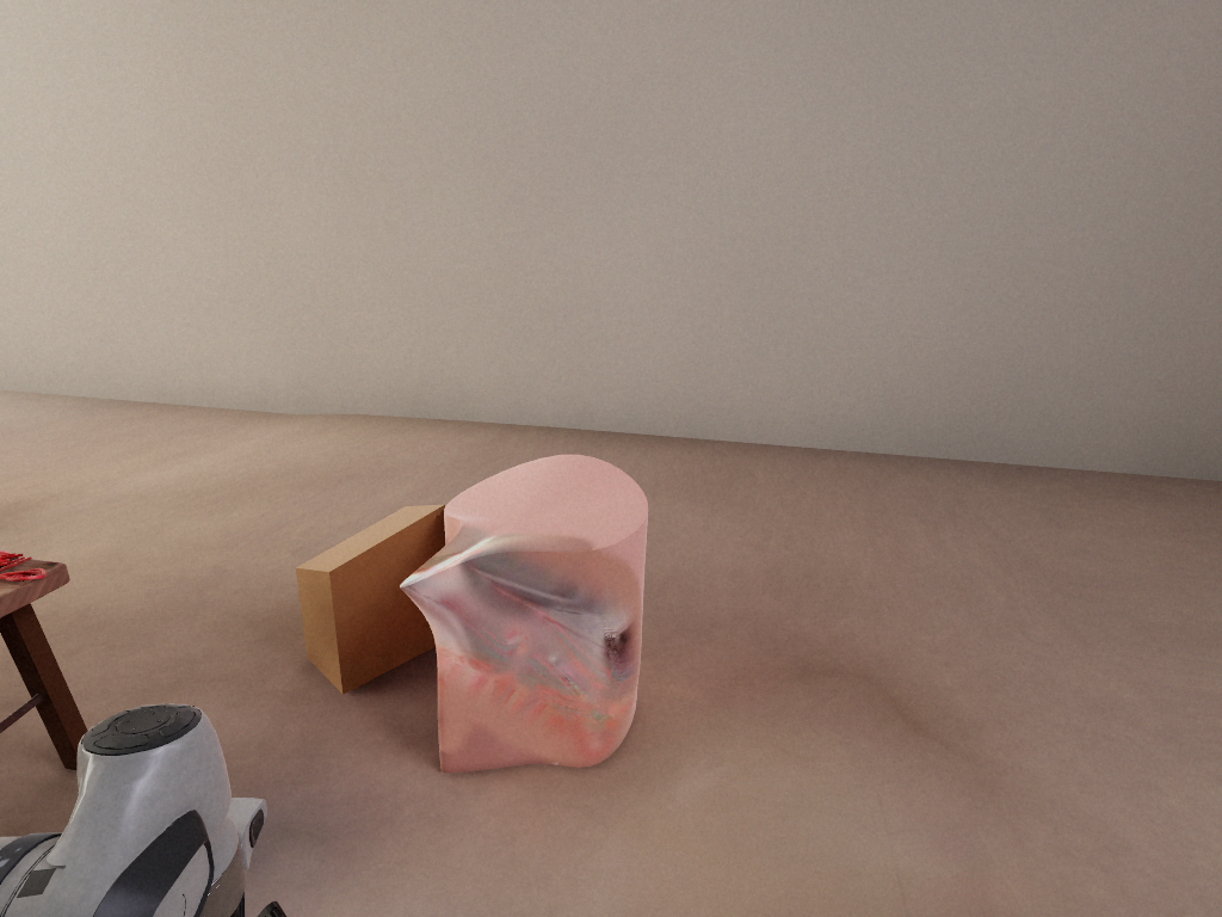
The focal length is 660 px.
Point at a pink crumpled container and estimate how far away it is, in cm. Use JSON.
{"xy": [492, 609], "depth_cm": 85.0}
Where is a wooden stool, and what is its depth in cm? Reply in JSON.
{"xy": [23, 641], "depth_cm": 82.6}
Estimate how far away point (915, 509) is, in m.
1.919
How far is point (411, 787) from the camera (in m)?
0.897
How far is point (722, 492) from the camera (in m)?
1.991
